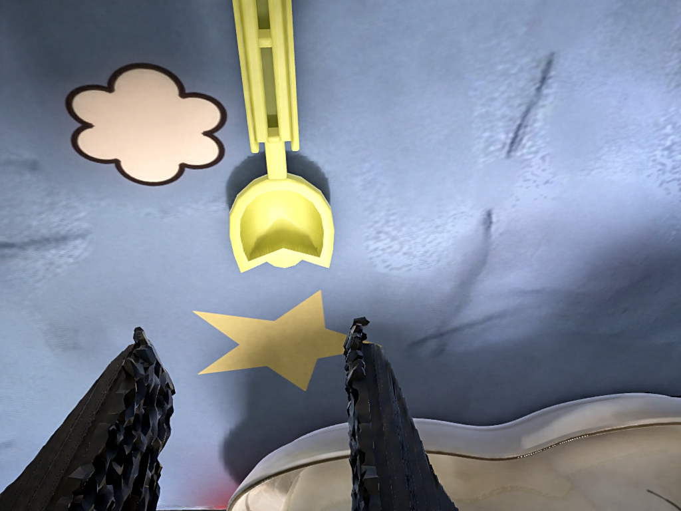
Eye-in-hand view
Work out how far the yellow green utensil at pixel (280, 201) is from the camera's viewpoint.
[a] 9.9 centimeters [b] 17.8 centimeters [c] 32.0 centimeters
[b] 17.8 centimeters
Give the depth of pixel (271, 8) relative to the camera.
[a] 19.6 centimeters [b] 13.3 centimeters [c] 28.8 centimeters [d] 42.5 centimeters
[b] 13.3 centimeters
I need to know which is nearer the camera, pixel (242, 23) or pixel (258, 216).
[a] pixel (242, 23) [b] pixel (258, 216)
[a] pixel (242, 23)
